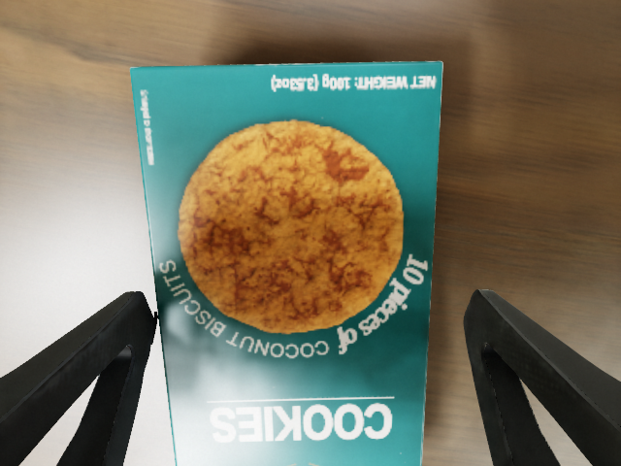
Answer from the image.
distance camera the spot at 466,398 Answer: 15.8 cm
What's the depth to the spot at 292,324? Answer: 10.3 cm
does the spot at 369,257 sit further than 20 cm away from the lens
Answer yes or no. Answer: no
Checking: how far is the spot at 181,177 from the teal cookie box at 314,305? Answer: 4.9 cm
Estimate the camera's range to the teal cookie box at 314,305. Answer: 10.2 cm
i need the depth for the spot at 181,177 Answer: 9.4 cm
